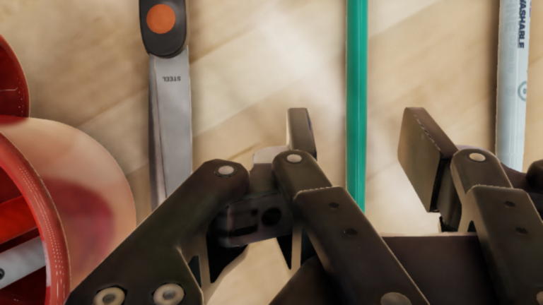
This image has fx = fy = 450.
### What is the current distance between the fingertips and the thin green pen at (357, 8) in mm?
Roughly 47 millimeters

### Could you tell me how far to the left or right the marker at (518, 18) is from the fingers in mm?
Right by 62 millimeters

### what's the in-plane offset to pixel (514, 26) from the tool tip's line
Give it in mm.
Right by 61 millimeters, up by 34 millimeters

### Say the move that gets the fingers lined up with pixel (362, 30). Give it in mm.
Right by 5 millimeters, up by 32 millimeters

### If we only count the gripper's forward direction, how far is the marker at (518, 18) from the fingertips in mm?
Roughly 18 millimeters

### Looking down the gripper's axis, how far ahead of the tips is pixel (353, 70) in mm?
Roughly 15 millimeters

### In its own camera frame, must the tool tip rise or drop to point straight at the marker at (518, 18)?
Up

